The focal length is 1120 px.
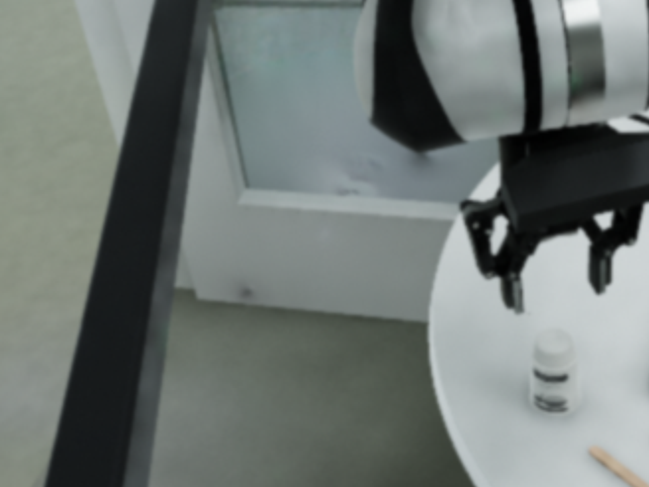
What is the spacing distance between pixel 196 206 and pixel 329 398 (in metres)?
0.43

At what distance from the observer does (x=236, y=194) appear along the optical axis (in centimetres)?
203.7

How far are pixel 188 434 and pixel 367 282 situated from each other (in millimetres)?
417

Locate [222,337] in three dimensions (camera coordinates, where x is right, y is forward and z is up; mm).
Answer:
(-193, 2157, -178)

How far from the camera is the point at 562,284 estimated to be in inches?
41.47

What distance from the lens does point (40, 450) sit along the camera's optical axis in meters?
2.00

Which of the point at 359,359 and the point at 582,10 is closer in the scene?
the point at 582,10

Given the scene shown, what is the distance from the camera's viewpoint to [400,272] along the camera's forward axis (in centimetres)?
202.8

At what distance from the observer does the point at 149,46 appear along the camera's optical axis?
17.95 inches

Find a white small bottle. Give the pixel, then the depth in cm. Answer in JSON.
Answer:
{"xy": [555, 398], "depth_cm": 91.2}

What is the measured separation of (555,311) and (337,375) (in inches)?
40.85

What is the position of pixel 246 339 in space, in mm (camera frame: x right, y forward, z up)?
(-147, 2142, -181)

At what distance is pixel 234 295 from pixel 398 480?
0.56 meters

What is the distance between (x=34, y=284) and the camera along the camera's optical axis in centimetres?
237.5

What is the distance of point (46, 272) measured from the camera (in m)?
2.40

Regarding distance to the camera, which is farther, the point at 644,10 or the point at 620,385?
the point at 620,385

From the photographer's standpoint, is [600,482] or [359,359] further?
[359,359]

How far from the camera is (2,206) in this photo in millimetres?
2623
